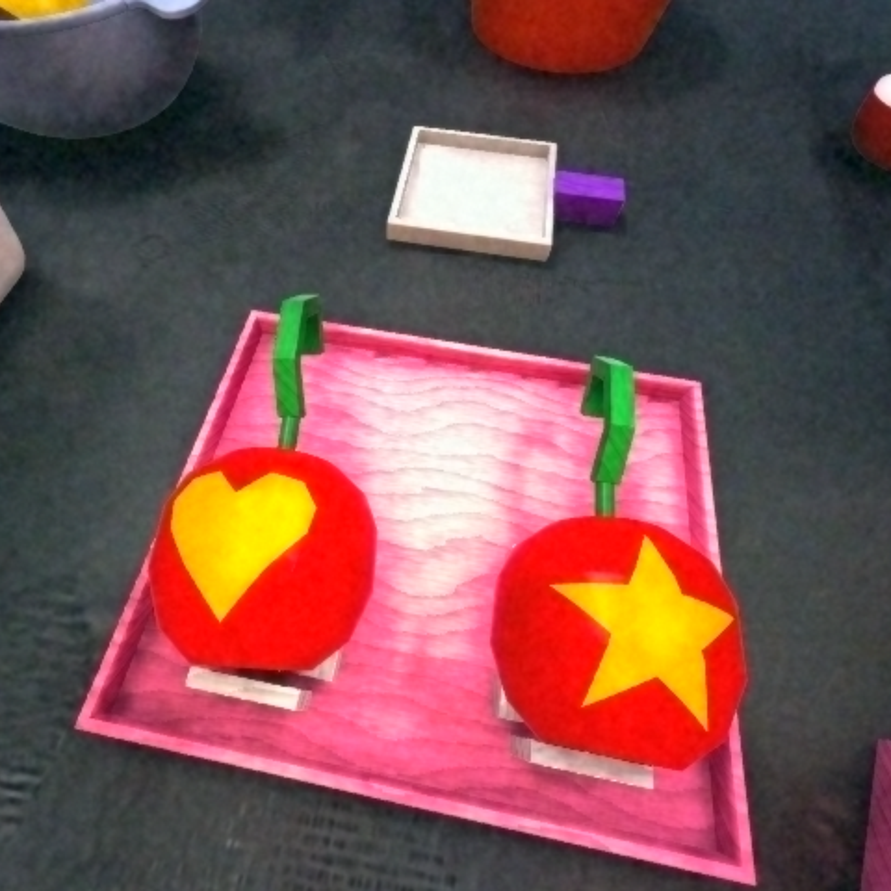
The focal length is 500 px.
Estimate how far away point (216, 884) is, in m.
0.108
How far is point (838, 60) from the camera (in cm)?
27.0
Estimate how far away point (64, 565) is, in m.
0.140
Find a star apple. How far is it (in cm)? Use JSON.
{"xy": [663, 626], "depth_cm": 8.2}
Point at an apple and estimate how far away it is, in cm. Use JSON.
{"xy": [266, 583], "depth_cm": 8.6}
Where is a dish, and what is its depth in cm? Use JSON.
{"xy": [470, 201], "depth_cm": 20.8}
